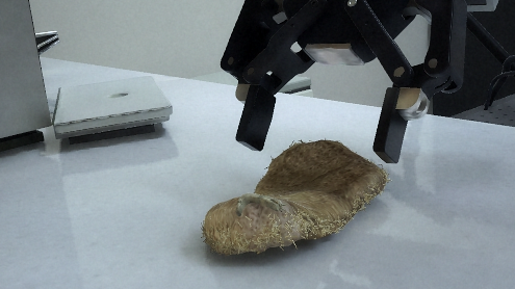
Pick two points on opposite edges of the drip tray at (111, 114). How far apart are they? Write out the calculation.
Actual span ≈ 10.0 cm
Edge pixels: (53, 117), (169, 101)
Apparent span = √((169 − 53)² + (117 − 101)²) = 117 px
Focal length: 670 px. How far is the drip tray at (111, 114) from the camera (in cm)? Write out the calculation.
Depth = focal length × actual span / apparent span = 670 × 10.0 / 117 = 57.3 cm
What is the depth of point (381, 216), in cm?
36.9
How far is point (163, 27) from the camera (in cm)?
190.2
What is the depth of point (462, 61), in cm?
37.1
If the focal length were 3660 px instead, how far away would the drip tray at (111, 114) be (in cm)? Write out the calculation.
Depth = focal length × actual span / apparent span = 3660 × 10.0 / 117 = 312.8 cm
